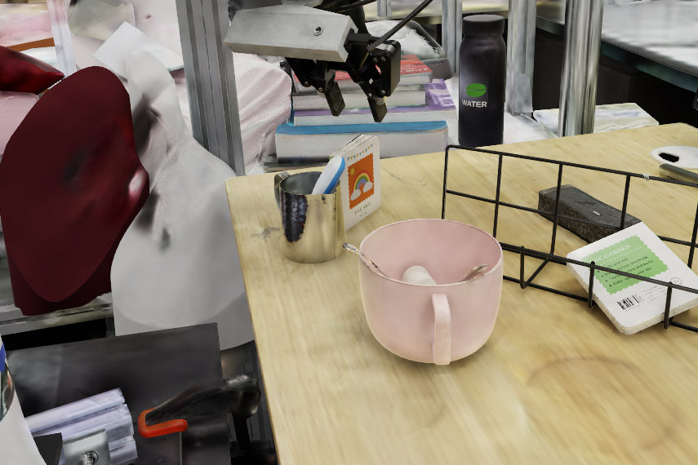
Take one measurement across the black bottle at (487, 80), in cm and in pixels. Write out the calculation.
True size ≈ 7.8 cm
Endpoints: (459, 80), (505, 81)
Apparent size = √((505 − 459)² + (81 − 80)²) = 46 px
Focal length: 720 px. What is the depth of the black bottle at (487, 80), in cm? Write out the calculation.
Distance from the camera = focal length × true size ÷ apparent size = 720 × 7.8 ÷ 46 = 122.1 cm
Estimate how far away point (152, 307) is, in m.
1.11
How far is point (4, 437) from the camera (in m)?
0.43
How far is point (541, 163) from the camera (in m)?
1.05
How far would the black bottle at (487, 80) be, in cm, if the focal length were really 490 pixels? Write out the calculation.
Distance from the camera = focal length × true size ÷ apparent size = 490 × 7.8 ÷ 46 = 83.1 cm
